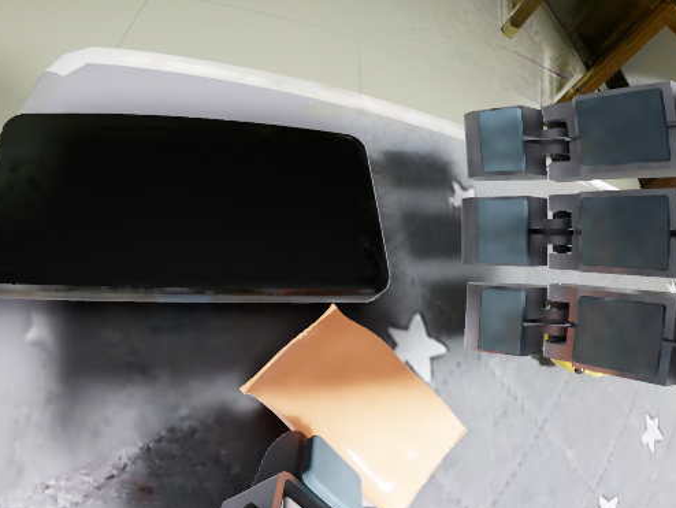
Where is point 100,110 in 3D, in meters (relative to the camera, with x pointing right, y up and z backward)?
(-0.103, 0.064, -0.160)

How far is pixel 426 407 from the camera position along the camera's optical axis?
129mm

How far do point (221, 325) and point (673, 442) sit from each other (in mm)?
285

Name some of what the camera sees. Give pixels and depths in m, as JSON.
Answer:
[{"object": "black phone", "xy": [37, 236], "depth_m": 0.118}, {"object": "orange packet", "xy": [349, 373], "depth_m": 0.127}]

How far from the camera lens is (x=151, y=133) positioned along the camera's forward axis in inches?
5.89

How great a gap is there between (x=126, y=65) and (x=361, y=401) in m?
0.182

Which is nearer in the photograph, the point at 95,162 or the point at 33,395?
the point at 33,395

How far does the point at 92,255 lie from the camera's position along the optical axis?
123mm

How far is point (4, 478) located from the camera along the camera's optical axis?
92 millimetres

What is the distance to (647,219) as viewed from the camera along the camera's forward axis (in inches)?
4.01

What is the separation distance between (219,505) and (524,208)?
0.457 ft

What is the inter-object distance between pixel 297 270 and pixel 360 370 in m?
0.041

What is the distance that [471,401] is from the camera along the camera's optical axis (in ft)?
0.530

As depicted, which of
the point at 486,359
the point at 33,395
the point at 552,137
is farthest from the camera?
the point at 486,359

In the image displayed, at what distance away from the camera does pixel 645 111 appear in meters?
0.098

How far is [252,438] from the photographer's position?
0.420ft

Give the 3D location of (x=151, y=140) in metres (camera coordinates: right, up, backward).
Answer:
(-0.071, 0.044, -0.148)

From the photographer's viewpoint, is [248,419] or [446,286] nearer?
[248,419]
